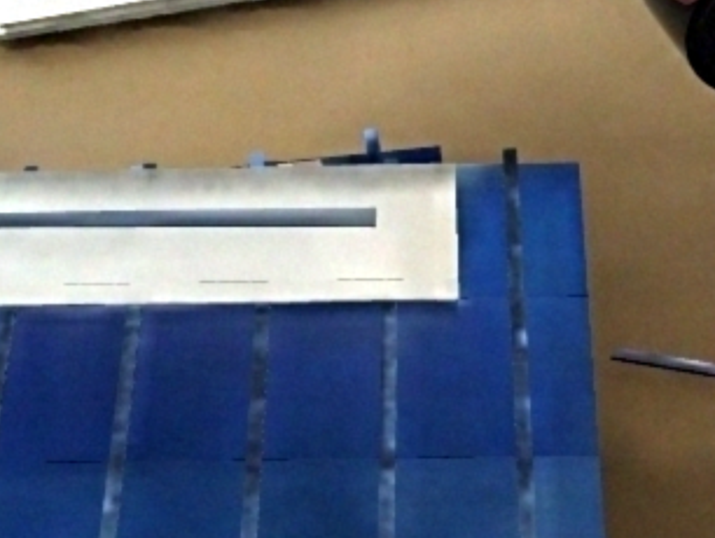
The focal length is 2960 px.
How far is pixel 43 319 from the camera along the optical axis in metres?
0.398

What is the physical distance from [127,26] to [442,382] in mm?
150

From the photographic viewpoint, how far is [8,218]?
413 mm

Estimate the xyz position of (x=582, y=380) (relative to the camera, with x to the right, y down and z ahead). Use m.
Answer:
(0.029, 0.014, 0.385)

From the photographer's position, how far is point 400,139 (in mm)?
485

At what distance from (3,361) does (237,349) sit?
31 mm

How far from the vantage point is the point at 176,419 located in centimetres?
38.2

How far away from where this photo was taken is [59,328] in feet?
1.302

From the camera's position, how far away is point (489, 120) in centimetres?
48.9

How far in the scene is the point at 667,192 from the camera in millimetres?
471

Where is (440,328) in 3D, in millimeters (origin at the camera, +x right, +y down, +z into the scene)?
(11, 8, 394)

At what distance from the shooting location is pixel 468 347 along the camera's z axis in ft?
1.282

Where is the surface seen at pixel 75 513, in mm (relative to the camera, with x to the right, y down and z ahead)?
(-35, 30, 369)

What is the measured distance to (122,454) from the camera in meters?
0.376
